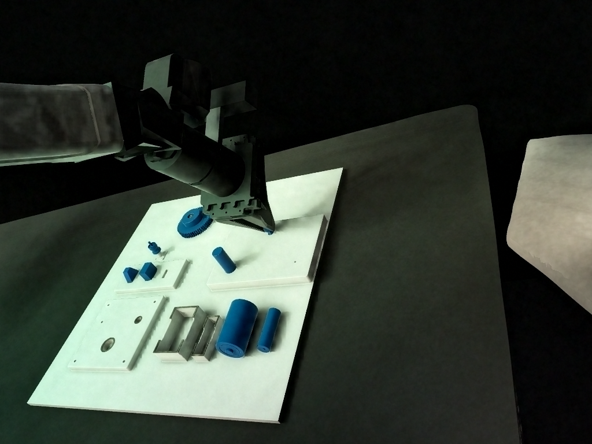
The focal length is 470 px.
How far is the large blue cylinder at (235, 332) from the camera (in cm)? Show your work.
Physical size ≈ 6.5 cm
Opposite edges: (228, 356), (246, 300)
Size in pixels = √((246 − 228)² + (356 − 300)²) = 59 px
Depth = focal length × physical size ÷ size in pixels = 470 × 6.5 ÷ 59 = 51.8 cm
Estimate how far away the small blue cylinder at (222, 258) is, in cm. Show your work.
Physical size ≈ 3.9 cm
Opposite edges: (215, 248), (232, 271)
Size in pixels = √((232 − 215)² + (271 − 248)²) = 29 px
Depth = focal length × physical size ÷ size in pixels = 470 × 3.9 ÷ 29 = 63.2 cm
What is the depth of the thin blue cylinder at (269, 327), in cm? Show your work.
Physical size ≈ 5.1 cm
Opposite edges: (262, 351), (275, 308)
Size in pixels = √((275 − 262)² + (351 − 308)²) = 45 px
Depth = focal length × physical size ÷ size in pixels = 470 × 5.1 ÷ 45 = 53.3 cm
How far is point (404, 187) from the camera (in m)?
0.626
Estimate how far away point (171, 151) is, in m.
0.465
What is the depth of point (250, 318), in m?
0.534
